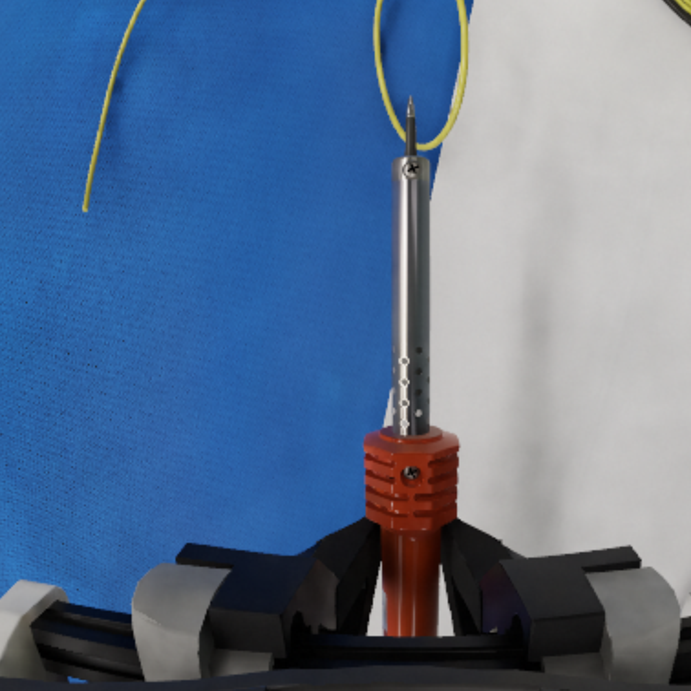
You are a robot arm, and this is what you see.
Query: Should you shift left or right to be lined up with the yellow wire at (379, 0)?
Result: left
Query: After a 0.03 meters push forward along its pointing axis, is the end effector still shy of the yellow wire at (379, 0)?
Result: yes
